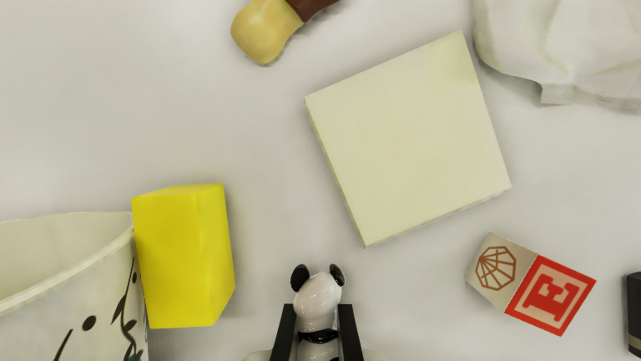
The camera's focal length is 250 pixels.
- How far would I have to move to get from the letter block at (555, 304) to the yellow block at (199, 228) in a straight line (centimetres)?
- About 15.7 cm, straight-line.
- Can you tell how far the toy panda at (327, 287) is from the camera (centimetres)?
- Looks like 11.6 cm.
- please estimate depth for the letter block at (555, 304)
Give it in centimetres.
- 11.1 cm.
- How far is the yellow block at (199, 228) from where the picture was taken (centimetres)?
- About 10.7 cm from the camera.
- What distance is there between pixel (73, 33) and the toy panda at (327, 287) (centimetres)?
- It's about 17.2 cm.
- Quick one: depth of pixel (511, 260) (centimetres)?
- 11.9 cm, roughly.
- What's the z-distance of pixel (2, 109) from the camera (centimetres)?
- Close to 12.9 cm.
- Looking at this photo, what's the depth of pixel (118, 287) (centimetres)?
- Close to 9.9 cm.
